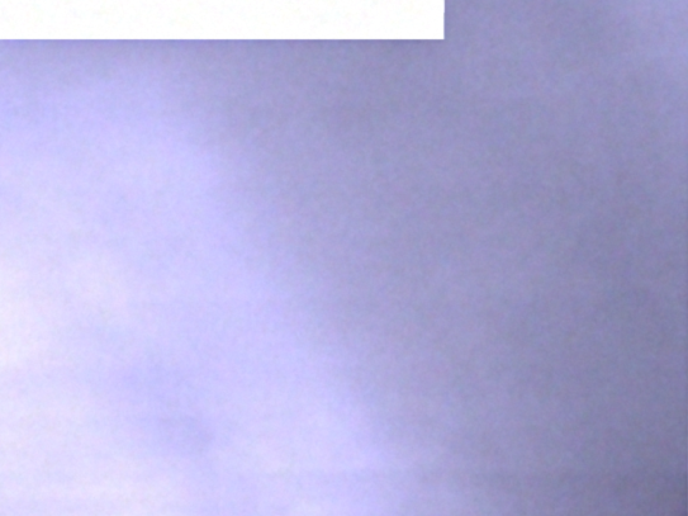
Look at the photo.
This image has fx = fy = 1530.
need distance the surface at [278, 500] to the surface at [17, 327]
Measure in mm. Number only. 18
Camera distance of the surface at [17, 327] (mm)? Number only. 85
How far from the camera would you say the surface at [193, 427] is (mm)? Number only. 86
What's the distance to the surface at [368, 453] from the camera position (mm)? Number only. 87
